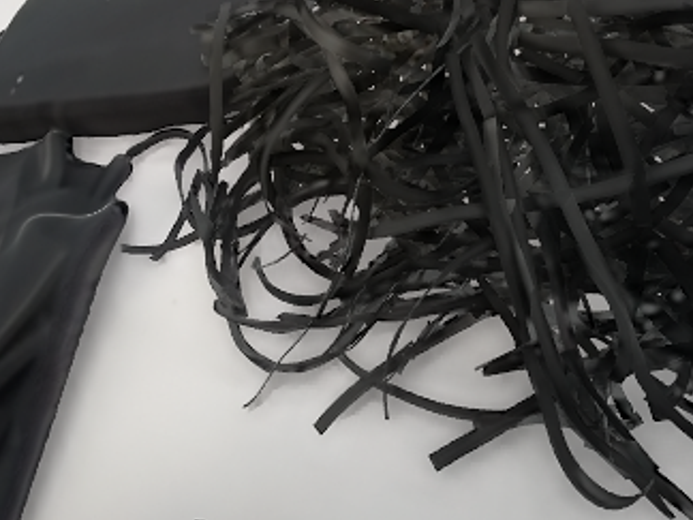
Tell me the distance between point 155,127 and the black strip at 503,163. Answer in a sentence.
The direct distance between point 155,127 and the black strip at 503,163 works out to 36.0 cm.
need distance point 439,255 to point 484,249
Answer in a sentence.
The 3D distance between point 439,255 and point 484,249 comes to 4.2 cm.
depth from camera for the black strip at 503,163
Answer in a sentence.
From where the picture was taken, the black strip at 503,163 is about 26.4 cm away.
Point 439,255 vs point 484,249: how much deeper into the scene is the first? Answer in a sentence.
Along the optical axis, point 439,255 lies beyond point 484,249 by 3.9 cm.
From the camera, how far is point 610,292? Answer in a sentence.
In this image, the depth of point 610,292 is roughly 23.2 cm.
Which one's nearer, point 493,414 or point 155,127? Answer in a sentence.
Of point 493,414 and point 155,127, nearest the camera position is point 493,414.
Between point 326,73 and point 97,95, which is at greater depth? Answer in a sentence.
Of point 326,73 and point 97,95, the one farther from the camera is point 97,95.
